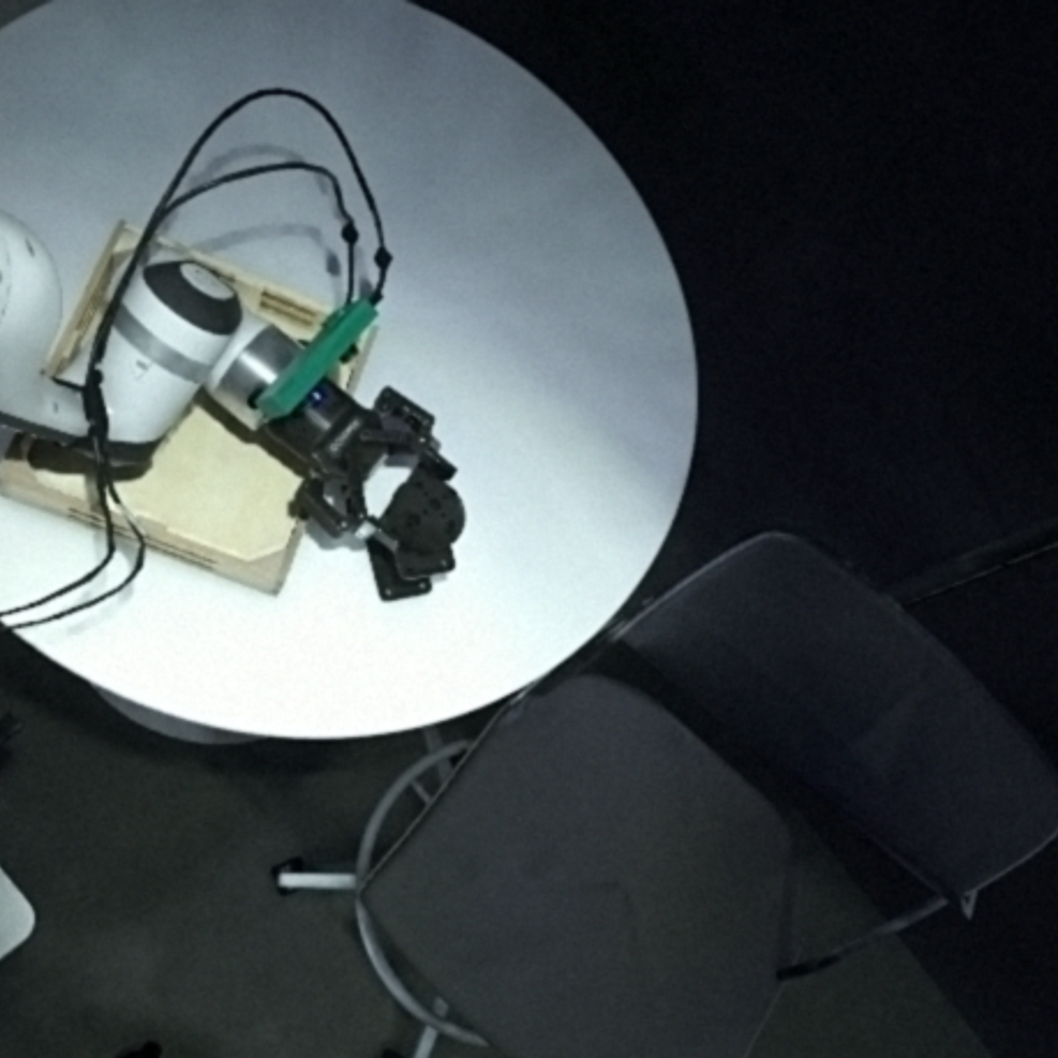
In the real scene, the chair near (675, 878) and the black angular support near (391, 578) are separated by 2.0 feet, point to point.
Width-wise, the black tapered disc comes in at 0.2 feet.
